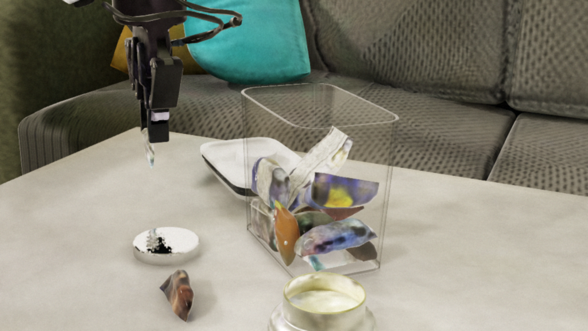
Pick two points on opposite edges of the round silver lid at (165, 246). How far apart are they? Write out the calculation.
Actual span ≈ 6.3 cm
Opposite edges: (133, 246), (199, 246)
Span in the image = 199 − 133 = 66 px
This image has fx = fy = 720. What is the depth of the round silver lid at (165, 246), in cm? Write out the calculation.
Depth = focal length × actual span ÷ span in the image = 720 × 6.3 ÷ 66 = 68.7 cm
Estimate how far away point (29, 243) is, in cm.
71.4
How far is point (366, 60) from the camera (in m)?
1.558
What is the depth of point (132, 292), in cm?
62.8
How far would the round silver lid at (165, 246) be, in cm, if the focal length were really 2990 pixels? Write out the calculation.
Depth = focal length × actual span ÷ span in the image = 2990 × 6.3 ÷ 66 = 285.4 cm
